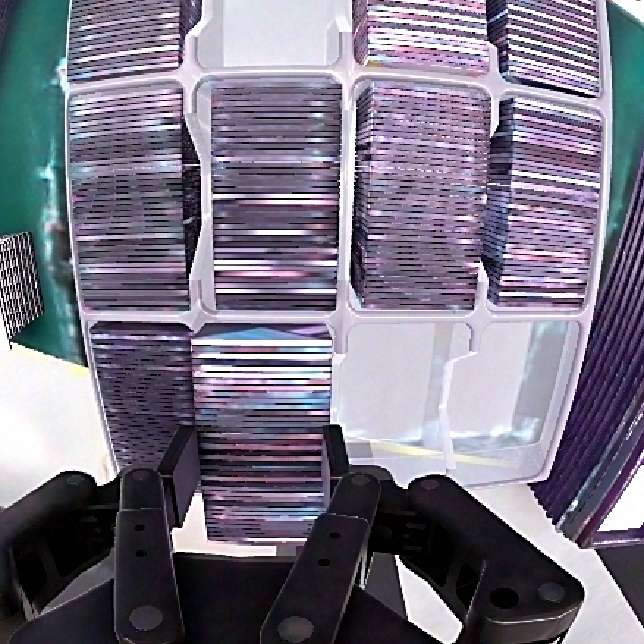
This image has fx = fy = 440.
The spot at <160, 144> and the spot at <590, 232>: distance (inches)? 7.3
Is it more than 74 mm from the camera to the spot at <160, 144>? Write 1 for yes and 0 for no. 1
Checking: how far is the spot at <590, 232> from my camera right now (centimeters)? 16.8
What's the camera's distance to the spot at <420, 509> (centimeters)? 10.4
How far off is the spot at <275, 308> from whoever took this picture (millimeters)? 172
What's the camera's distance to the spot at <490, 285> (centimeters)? 18.4
